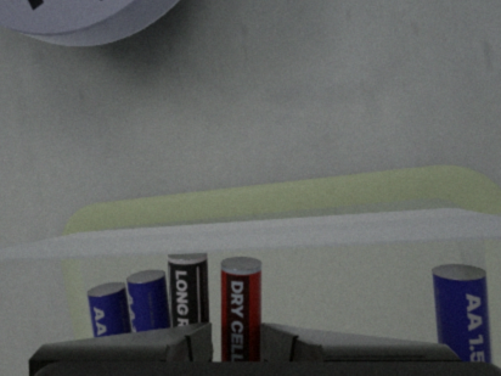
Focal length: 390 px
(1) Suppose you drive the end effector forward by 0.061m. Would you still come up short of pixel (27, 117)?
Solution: no
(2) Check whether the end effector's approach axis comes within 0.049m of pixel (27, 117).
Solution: no
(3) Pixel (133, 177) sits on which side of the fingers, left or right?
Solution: left
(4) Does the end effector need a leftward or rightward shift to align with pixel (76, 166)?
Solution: left
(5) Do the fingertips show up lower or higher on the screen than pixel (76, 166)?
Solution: lower
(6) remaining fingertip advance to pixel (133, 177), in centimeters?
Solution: 2.2cm
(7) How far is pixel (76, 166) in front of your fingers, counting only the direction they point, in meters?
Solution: 0.028m
